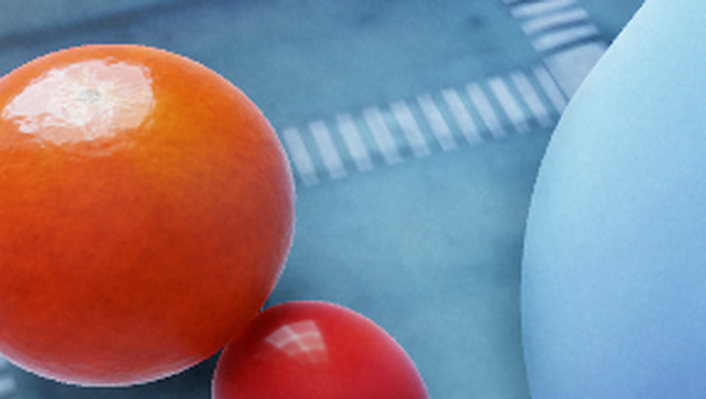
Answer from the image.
3D dist point (77, 222) to the orange tangerine at (153, 217) ... 0.008 m.
point (557, 269) ↔ point (188, 348) distance ... 0.050 m.
camera range to the orange tangerine at (153, 217) ... 0.120 m.
point (616, 360) → point (239, 363) length ... 0.043 m.
farther object (point (77, 222) | point (557, 269)) ... Point (557, 269).
lens-to-point (690, 237) distance ... 0.118 m.
